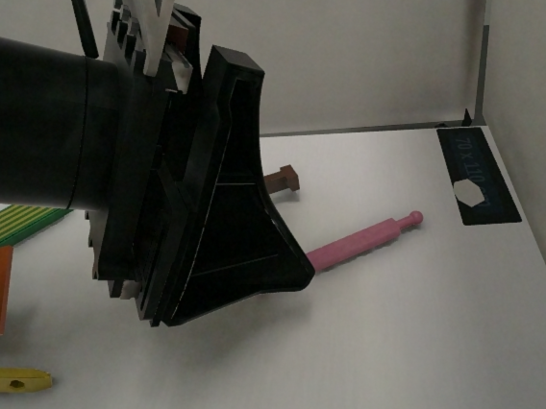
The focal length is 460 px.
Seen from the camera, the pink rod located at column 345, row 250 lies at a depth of twenty-seven centimetres.
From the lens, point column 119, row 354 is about twenty-five centimetres away.
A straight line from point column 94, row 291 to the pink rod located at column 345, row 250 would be sixteen centimetres long.
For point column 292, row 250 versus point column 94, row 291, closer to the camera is point column 292, row 250.
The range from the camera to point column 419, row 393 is twenty-one centimetres.
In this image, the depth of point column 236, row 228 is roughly nineteen centimetres.
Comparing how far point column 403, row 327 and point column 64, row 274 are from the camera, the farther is point column 64, row 274.
